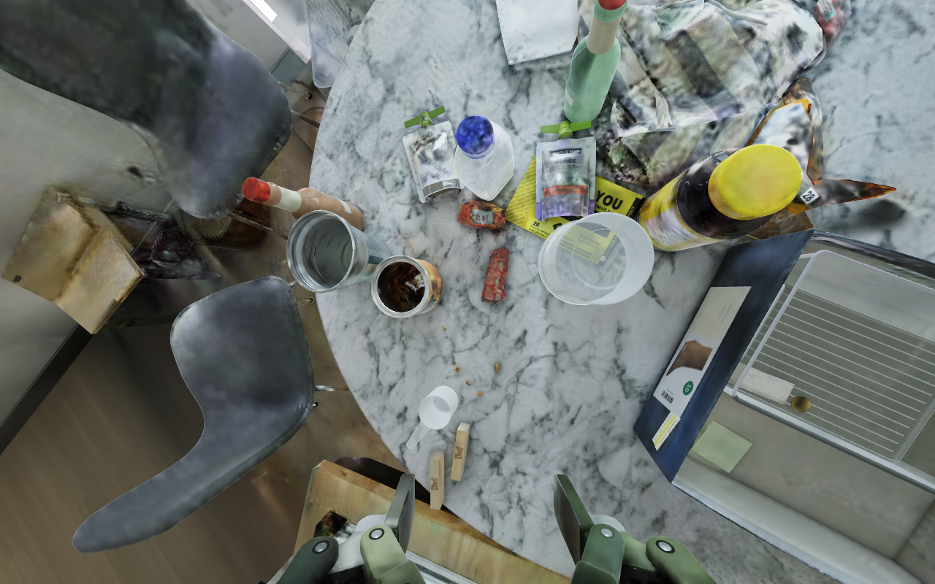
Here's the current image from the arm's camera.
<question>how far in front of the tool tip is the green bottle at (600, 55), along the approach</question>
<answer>13.2 cm.</answer>
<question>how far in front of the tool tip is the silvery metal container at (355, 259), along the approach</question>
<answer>19.2 cm.</answer>
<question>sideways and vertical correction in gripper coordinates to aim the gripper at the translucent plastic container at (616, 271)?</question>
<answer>12.8 cm right, then 12.5 cm up.</answer>
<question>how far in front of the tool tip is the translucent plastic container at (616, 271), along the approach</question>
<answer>11.2 cm.</answer>
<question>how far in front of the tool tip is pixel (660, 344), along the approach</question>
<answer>23.0 cm.</answer>
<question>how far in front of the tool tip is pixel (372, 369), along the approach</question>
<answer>32.1 cm.</answer>
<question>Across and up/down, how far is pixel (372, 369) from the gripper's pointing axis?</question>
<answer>16.2 cm left, then 2.0 cm down.</answer>
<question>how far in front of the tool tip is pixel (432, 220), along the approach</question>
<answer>29.3 cm.</answer>
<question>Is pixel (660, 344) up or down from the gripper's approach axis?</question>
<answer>Up.</answer>
